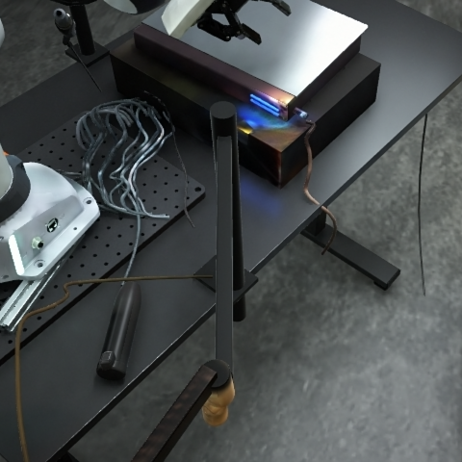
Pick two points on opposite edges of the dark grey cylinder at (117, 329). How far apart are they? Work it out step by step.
Real span ≈ 3.8 cm
Endpoints: (107, 327), (134, 334)
Apparent span = √((134 - 107)² + (334 - 327)²) = 28 px
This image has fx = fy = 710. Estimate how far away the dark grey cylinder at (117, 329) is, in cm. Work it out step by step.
Distance from the camera = focal length × real span / apparent span = 710 × 3.8 / 28 = 96.4 cm
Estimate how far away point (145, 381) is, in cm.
186.3
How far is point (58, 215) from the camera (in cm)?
106.2
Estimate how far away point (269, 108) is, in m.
1.20
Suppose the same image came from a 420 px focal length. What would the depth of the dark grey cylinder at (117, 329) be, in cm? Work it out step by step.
Distance from the camera = focal length × real span / apparent span = 420 × 3.8 / 28 = 57.0 cm
